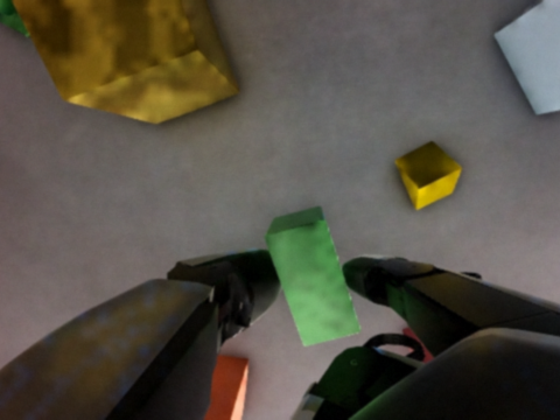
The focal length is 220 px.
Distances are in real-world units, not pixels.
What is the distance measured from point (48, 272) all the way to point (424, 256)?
28.6 centimetres

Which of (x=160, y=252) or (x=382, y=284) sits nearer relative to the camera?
(x=382, y=284)

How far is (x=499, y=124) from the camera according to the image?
131 mm

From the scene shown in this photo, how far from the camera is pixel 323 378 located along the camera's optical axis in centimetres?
6.9

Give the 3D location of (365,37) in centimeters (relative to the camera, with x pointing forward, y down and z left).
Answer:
(13.3, -10.6, -5.5)

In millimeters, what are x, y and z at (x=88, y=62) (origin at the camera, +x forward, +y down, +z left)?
(99, -58, 74)

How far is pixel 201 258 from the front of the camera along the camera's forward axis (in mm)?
87

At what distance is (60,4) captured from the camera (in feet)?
0.314

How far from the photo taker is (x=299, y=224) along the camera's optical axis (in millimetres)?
94

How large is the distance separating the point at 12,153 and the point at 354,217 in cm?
24.0

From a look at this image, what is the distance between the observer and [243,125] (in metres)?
0.153

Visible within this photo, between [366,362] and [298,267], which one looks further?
[298,267]

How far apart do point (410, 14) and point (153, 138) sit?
18.1 centimetres

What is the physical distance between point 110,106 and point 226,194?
0.074 metres

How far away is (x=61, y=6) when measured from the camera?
96mm

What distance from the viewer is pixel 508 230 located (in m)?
0.144

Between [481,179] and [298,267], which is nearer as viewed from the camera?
[298,267]
